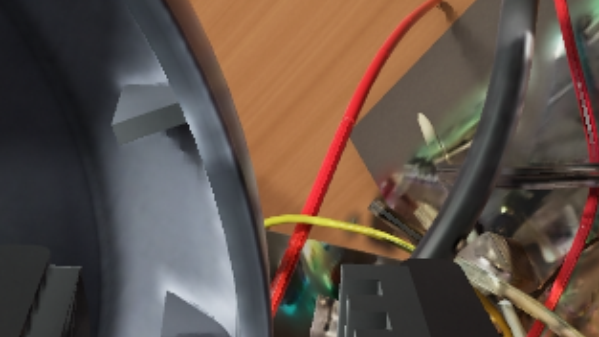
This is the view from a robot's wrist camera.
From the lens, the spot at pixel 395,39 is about 32.5 centimeters away.
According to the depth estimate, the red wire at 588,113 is 33.8 centimeters from the camera.
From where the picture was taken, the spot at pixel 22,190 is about 8.0 centimeters away.
